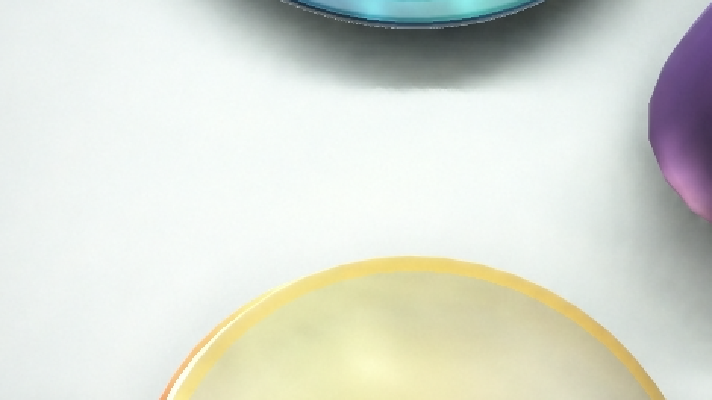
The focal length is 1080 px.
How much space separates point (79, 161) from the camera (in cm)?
19.3

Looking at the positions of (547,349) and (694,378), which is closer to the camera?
(547,349)

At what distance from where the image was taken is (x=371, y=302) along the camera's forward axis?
120 millimetres

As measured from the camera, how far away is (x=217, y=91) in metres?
0.194

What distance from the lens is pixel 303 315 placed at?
121 mm

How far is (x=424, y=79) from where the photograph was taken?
0.192 m

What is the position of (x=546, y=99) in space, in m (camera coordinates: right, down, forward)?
(0.034, -0.018, 0.190)

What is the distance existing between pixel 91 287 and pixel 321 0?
63mm

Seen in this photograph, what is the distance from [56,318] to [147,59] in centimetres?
4.8

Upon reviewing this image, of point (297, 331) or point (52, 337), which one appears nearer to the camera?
point (297, 331)

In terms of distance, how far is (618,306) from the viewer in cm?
18.2

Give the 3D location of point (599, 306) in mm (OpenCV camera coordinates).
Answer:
(42, 18, 182)

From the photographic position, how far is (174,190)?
7.51 inches

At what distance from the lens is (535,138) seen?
189 millimetres

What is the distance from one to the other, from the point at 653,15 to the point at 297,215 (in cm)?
7.3

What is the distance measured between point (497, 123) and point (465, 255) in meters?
0.024

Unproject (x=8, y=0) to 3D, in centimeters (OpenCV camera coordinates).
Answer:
(-6.3, -3.6, 20.0)

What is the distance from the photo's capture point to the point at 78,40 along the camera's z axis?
197mm

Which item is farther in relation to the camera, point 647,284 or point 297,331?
point 647,284

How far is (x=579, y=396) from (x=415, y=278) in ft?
0.074

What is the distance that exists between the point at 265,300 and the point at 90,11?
0.094 meters
